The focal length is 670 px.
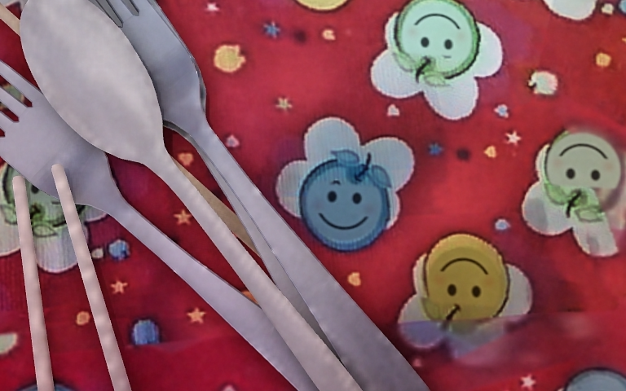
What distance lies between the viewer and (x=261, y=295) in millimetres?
190

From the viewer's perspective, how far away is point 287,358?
192mm

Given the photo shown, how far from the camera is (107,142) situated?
0.194 metres

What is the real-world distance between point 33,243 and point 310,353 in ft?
0.289

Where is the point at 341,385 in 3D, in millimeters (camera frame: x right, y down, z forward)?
(8, 53, 185)

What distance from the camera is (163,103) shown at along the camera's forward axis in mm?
198

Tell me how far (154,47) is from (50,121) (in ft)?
0.126

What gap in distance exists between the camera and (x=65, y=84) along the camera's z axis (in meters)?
0.191

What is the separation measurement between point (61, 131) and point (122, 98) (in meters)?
0.027

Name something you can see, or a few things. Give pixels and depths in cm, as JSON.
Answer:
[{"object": "spoon", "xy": [85, 71], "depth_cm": 18.9}, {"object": "wooden chopstick", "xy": [94, 284], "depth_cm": 19.2}, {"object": "grey fork", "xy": [175, 96], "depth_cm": 19.8}]

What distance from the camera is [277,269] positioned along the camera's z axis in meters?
0.191

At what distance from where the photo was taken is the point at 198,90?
198 mm

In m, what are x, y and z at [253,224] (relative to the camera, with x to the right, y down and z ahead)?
(-0.017, 0.008, 0.192)

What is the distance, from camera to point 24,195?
0.654 feet

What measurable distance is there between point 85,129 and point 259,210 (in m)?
0.057
